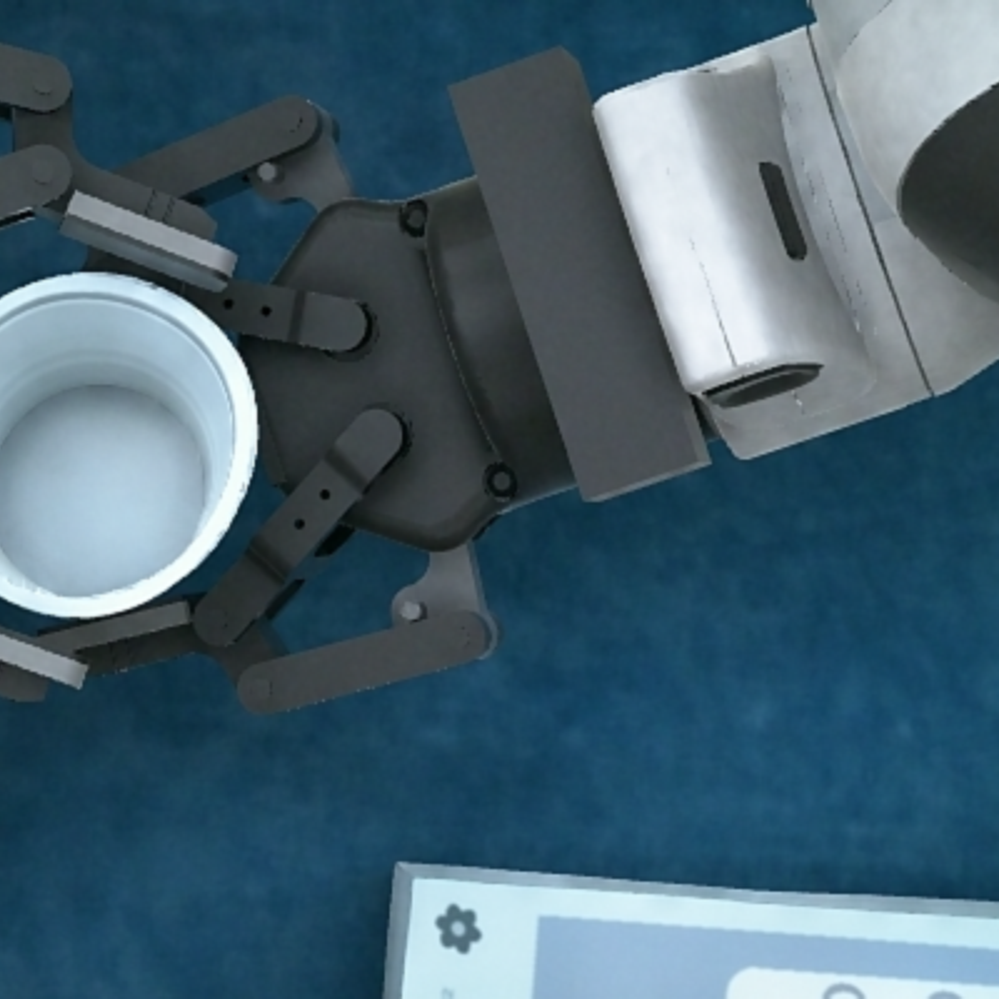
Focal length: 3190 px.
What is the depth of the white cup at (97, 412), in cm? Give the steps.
Real size ≈ 7.4 cm
Endpoints: (5, 598), (158, 292)
Size in the image = √((158 - 5)² + (598 - 292)²) = 342 px
Distance = focal length × real size / size in the image = 3190 × 7.4 / 342 = 69.0 cm
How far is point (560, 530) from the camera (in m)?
0.858
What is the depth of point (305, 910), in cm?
84.2
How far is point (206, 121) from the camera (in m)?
0.859
